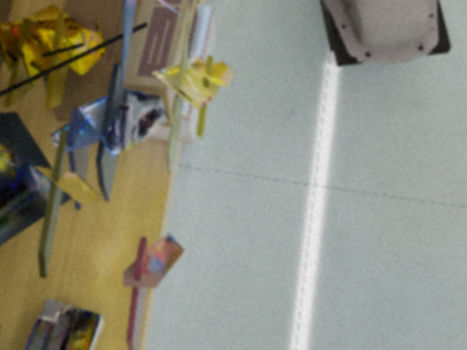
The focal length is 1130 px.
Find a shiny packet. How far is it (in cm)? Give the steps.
Pixel: (123, 115)
Edges: (79, 108), (132, 146)
Size in the image = √((132 - 79)² + (146 - 108)²) = 65 px
True size ≈ 7.3 cm
Distance from the camera = focal length · true size / size in the image = 1130 · 7.3 / 65 = 126.9 cm
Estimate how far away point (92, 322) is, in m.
1.45
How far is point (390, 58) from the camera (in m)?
1.66
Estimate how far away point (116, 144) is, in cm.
118.5
